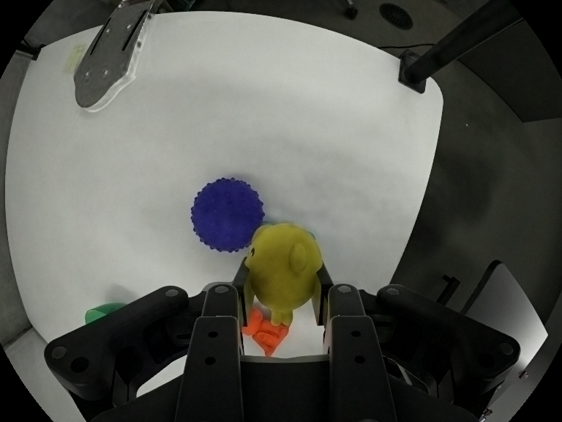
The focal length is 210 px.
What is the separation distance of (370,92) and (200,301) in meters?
0.311

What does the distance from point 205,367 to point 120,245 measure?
1.237 feet

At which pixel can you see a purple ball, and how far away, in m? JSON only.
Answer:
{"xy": [225, 216], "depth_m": 0.200}

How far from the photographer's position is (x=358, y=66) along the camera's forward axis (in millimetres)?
244

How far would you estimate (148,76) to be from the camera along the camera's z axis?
252mm

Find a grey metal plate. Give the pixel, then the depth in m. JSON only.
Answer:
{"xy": [118, 31], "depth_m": 0.214}

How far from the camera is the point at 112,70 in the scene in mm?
228

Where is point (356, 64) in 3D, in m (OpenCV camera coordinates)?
(0.109, -0.211, 0.244)

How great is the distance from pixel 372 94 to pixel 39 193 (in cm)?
75.4

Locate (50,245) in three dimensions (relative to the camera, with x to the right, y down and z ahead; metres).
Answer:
(-0.587, 0.087, 0.311)

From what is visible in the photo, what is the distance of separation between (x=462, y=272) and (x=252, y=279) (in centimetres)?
147.6

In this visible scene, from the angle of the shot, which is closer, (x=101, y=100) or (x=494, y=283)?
(x=494, y=283)

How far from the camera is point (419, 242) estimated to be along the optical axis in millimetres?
929

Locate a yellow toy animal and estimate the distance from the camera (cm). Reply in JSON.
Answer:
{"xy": [279, 275], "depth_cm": 8.9}

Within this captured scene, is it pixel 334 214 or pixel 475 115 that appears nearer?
pixel 334 214

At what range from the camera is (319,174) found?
27.2cm

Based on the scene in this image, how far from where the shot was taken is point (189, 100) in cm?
25.9

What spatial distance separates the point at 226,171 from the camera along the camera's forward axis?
0.900 feet

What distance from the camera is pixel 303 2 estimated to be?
2.435 ft

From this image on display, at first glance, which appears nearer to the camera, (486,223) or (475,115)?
(475,115)
